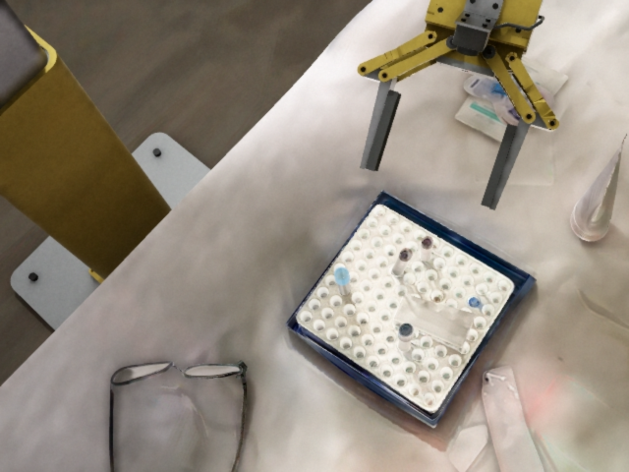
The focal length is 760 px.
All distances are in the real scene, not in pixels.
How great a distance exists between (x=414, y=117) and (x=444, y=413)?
0.329 metres

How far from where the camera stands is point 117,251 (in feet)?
3.932

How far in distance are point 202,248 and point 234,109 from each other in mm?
881

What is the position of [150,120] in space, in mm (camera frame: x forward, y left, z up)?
(1676, 359, 254)

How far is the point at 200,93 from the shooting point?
1687mm

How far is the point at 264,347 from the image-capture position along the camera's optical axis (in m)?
0.789

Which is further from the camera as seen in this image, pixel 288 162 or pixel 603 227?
pixel 288 162

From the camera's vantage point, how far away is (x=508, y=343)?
76.5cm

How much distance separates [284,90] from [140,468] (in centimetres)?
106.7

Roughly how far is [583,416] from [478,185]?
0.260m

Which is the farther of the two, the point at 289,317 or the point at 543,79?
the point at 543,79

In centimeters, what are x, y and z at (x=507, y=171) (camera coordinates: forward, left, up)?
(60.3, -15.2, 5.1)

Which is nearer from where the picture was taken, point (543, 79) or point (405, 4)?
point (543, 79)

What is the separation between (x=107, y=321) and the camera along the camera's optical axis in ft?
2.677

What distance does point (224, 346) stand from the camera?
31.24 inches

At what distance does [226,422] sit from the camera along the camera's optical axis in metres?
0.766

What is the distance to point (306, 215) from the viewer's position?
0.835 m
